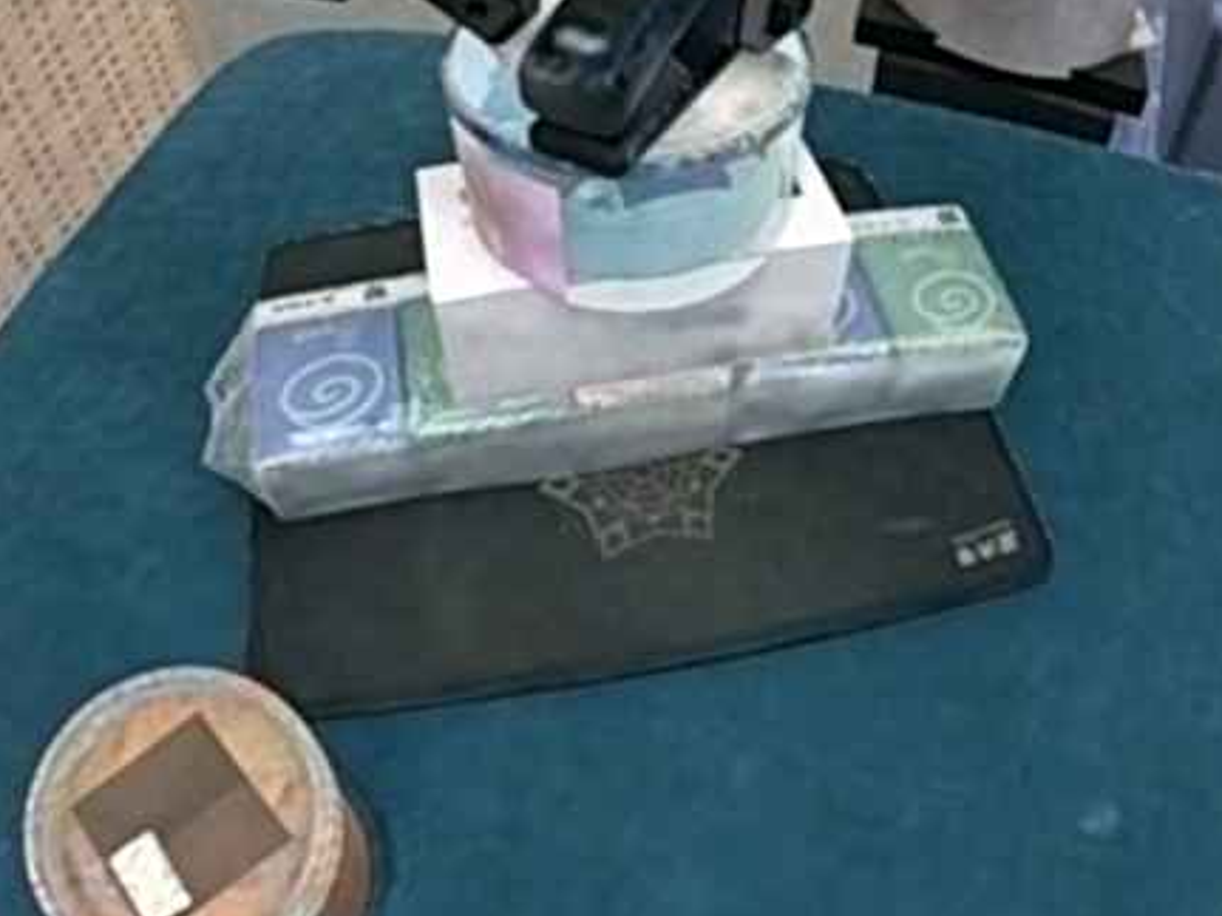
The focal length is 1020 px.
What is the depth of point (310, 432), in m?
0.330
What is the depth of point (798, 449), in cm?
35.5
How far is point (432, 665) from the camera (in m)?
0.321
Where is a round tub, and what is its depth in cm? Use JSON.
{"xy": [591, 233], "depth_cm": 25.9}
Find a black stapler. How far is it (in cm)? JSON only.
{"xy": [662, 26], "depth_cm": 21.8}
